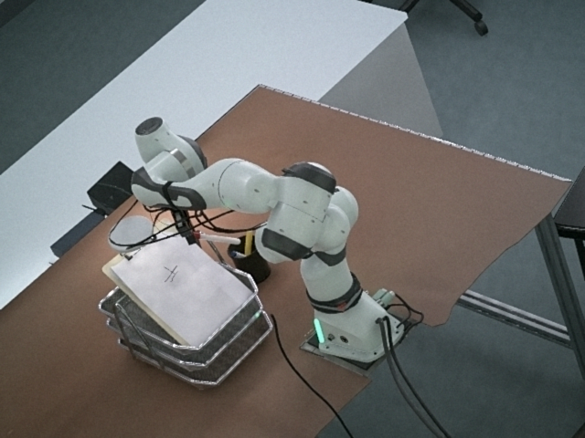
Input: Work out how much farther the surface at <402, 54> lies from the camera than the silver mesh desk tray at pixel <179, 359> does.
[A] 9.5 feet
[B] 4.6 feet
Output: B
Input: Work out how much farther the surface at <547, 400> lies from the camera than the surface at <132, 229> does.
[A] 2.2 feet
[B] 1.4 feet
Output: A
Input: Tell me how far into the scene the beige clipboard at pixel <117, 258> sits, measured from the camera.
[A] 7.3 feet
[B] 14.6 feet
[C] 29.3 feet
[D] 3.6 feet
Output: B
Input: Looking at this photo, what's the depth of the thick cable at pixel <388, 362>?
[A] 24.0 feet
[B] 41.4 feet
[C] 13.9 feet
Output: C
